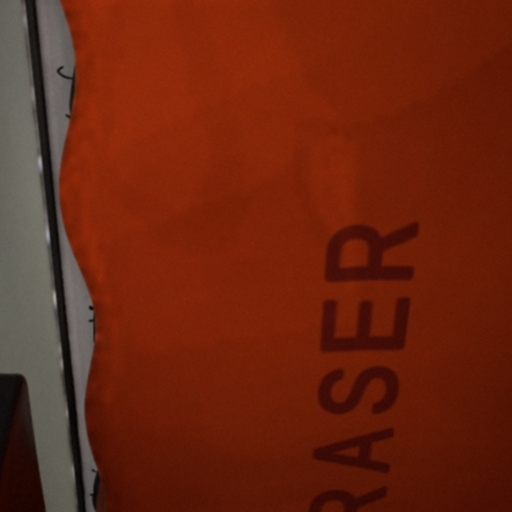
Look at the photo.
### How far is pixel x=37, y=87 from me, looking through this camera?
10.4 cm

### find the forward offset of pixel x=12, y=204 from the fingertips along the gripper's pointing direction
38.0 cm

### Which way should you move, and how far in each direction, so you point directly at pixel x=37, y=87?
2.9 cm left, then 3.3 cm up

### Which horizontal and vertical shift centers the end effector on pixel x=68, y=327?
2.9 cm left, then 0.4 cm up

### Is pixel x=12, y=204 right of the gripper or left of it?
Left

